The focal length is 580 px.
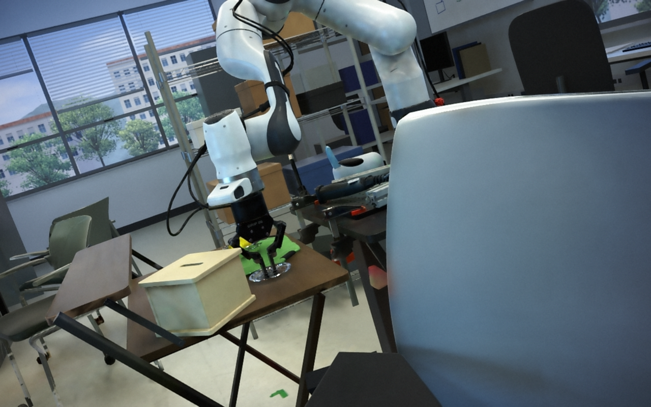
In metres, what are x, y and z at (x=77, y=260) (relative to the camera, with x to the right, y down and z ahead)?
(-0.620, 0.143, 1.446)

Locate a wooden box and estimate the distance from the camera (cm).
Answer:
(186,304), 106.6 cm

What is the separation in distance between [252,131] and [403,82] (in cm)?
46.5

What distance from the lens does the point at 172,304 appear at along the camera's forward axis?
108.4cm

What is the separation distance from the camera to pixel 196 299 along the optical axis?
3.443 ft

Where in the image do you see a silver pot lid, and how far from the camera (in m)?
(260, 275), 1.279 m

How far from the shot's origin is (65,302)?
105.8 centimetres

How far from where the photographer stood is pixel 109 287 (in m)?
1.073

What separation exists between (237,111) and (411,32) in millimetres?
1455

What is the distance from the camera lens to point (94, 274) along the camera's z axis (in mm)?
1225

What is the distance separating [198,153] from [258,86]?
5.061ft

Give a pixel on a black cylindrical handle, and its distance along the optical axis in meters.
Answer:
(326,196), 1.571 meters

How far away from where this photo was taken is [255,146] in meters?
1.257

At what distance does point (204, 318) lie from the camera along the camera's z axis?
1.054 meters

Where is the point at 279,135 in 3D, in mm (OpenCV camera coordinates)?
(-98, -144, 1232)

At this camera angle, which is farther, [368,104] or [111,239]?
[368,104]

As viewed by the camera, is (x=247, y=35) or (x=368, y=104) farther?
(x=368, y=104)

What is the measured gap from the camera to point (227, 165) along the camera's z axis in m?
1.196

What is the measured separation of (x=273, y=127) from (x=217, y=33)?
30.7 cm

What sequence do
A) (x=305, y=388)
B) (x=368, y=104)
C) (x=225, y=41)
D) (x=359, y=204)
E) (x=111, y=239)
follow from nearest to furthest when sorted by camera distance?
(x=305, y=388) → (x=225, y=41) → (x=359, y=204) → (x=111, y=239) → (x=368, y=104)
